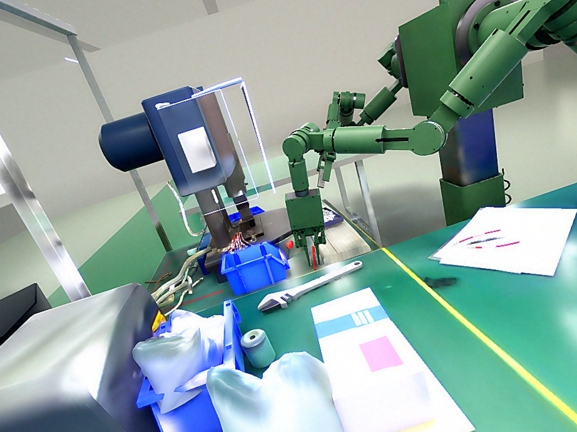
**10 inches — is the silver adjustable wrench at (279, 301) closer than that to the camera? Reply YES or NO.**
NO.

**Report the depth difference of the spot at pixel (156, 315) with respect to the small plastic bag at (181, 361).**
~8.6 inches.

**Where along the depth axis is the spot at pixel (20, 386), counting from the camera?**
~18.9 inches.

